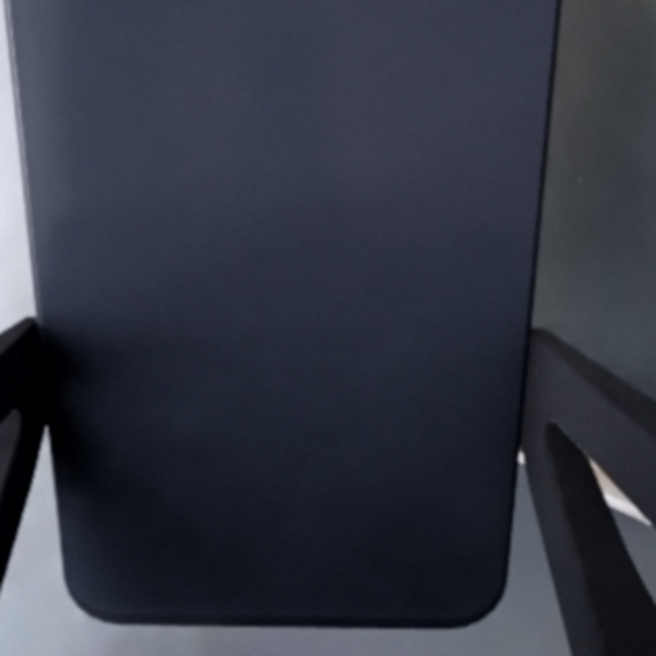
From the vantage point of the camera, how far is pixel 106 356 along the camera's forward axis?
101mm

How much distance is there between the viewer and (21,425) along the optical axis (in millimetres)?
97

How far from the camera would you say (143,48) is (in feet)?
0.27

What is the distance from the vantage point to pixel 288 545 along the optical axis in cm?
11.6

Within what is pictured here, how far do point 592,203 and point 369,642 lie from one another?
0.20m

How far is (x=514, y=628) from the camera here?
0.969 feet

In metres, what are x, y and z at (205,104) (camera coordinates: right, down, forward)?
(-0.018, -0.032, 0.087)

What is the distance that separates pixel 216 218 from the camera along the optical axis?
0.09 meters

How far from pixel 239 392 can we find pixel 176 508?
2.3 centimetres

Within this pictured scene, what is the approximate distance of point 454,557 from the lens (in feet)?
0.39

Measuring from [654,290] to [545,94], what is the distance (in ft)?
0.59

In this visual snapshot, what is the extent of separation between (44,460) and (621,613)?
21.3cm

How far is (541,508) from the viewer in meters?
0.11

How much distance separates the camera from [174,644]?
28.5 cm

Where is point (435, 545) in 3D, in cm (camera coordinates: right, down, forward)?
(1.8, 3.5, 11.8)

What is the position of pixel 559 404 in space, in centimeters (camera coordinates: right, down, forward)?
(3.3, 1.0, 9.8)
